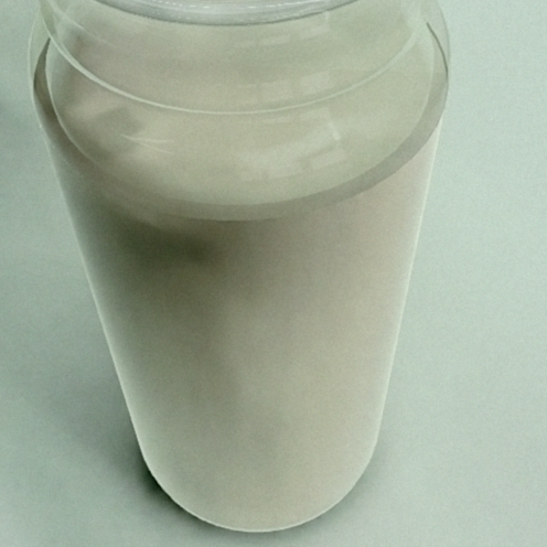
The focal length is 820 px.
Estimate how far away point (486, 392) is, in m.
0.251
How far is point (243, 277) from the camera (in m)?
0.128
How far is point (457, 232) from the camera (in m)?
0.292
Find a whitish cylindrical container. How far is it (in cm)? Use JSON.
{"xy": [242, 138], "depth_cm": 11.2}
